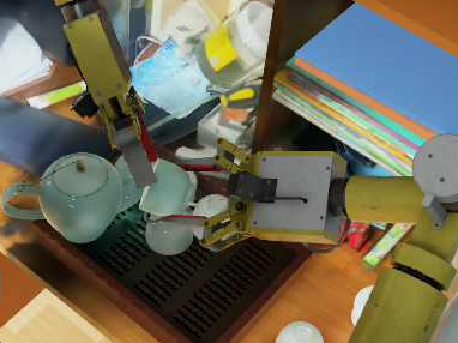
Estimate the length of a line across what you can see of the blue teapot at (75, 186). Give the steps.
Real size: about 10.6 cm
Edge pixels: (57, 230), (89, 153)
Apparent size = sqrt((89 - 57)^2 + (230 - 153)^2) = 83 px
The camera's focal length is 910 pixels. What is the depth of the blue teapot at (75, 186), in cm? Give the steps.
Depth = focal length * real size / apparent size = 910 * 10.6 / 83 = 116.2 cm
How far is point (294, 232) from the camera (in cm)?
96.0
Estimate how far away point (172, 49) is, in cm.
148.8
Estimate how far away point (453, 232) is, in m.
0.84
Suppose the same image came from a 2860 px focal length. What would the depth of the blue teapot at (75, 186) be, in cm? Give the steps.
Depth = focal length * real size / apparent size = 2860 * 10.6 / 83 = 365.3 cm
